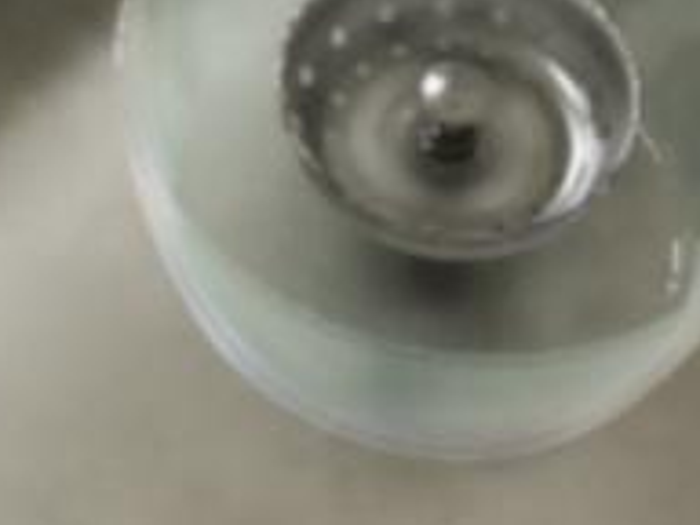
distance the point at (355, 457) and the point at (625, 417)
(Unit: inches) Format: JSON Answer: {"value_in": 2.5}
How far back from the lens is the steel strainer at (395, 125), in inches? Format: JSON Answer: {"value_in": 18.0}
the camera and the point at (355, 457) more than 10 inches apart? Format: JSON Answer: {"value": true}
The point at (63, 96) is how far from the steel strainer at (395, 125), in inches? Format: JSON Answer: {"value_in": 3.5}
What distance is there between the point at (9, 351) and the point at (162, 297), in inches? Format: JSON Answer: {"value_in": 1.5}
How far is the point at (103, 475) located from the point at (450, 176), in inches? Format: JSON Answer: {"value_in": 4.0}
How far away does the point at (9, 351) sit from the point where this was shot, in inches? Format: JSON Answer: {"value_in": 17.9}
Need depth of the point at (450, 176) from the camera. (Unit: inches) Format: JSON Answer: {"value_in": 17.8}
